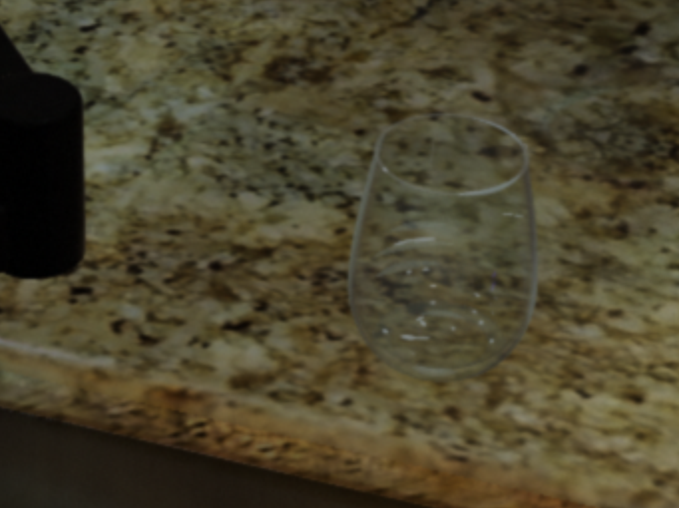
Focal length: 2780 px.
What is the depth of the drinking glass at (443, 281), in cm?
121.9
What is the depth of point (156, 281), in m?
1.282
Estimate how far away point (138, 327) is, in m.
1.251
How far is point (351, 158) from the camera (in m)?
1.385
